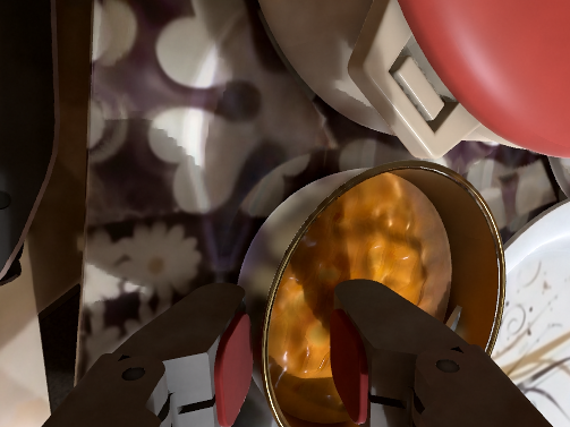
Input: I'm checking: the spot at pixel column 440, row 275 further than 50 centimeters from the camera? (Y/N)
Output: N
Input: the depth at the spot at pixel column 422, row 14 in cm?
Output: 12.8
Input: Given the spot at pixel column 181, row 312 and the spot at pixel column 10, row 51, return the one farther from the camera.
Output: spot at pixel column 10, row 51
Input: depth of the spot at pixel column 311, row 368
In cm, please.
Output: 20.0
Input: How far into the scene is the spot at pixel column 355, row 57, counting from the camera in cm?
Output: 13.5
